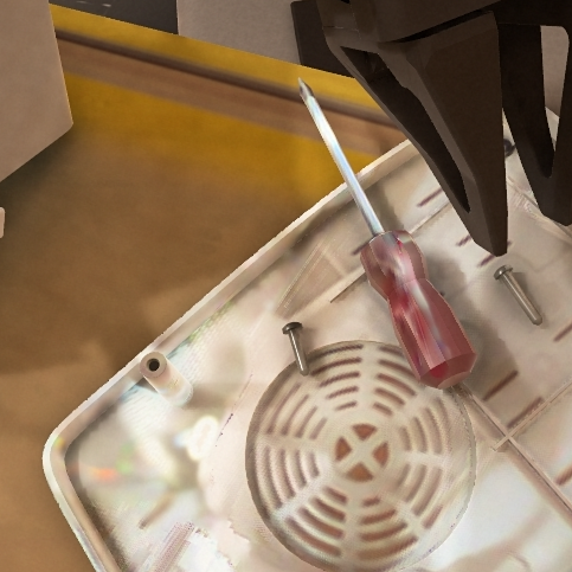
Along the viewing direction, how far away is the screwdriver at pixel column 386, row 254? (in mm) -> about 228 mm
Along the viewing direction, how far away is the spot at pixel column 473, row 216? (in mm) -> about 193 mm
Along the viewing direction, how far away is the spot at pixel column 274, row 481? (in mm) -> about 224 mm
